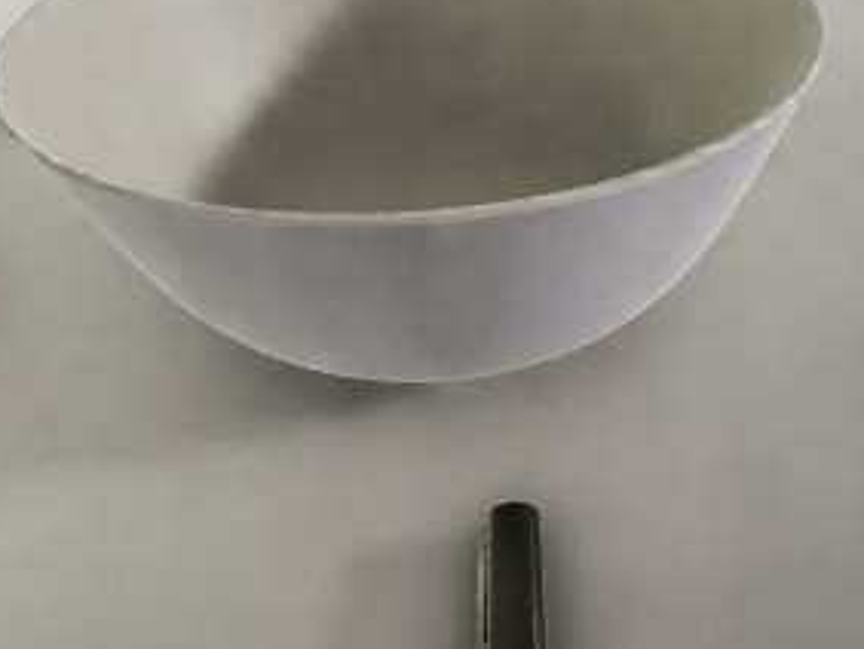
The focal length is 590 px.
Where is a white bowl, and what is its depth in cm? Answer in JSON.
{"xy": [461, 145], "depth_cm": 20.8}
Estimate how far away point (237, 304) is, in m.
0.100
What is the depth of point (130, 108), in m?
0.154
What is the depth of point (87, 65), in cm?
14.2
